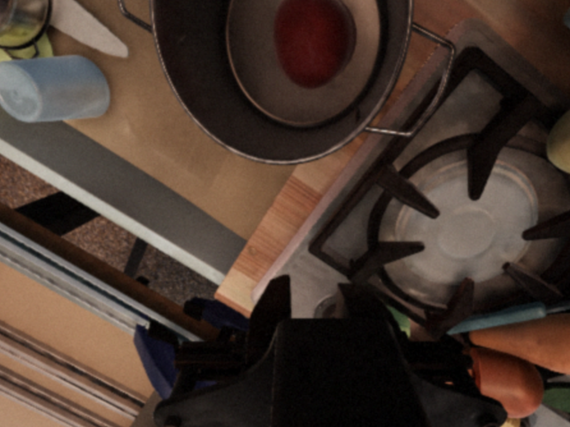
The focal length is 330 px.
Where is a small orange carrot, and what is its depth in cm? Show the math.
Pixel: (542, 339)
Edge pixels: (544, 317), (544, 366)
Apparent span = 366 - 317 = 49 px
Real span ≈ 2.7 cm
Depth = focal length · real span / apparent span = 330 · 2.7 / 49 = 18.2 cm
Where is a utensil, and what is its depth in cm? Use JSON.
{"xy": [476, 322], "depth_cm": 20.6}
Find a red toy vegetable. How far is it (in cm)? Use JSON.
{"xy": [311, 50], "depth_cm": 13.2}
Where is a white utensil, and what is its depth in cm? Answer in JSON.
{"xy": [61, 14], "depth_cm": 25.4}
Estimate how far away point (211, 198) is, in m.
0.314
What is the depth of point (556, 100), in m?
0.156
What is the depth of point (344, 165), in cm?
20.0
